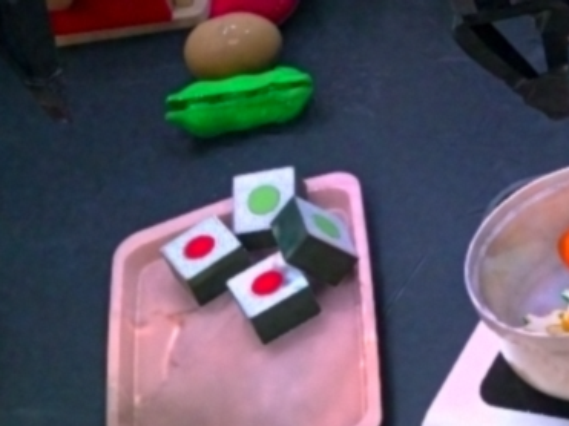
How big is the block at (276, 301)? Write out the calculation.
Real size ≈ 4.2 cm
Edge pixels: (255, 265), (292, 329)
Apparent size = √((292 - 255)² + (329 - 265)²) = 74 px
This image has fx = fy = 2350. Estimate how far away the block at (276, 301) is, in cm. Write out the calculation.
Distance = focal length · real size / apparent size = 2350 · 4.2 / 74 = 133.4 cm
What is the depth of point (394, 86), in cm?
139.6
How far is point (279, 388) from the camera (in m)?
1.24
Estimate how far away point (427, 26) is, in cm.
142.8
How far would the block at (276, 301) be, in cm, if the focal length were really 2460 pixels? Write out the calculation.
Distance = focal length · real size / apparent size = 2460 · 4.2 / 74 = 139.6 cm
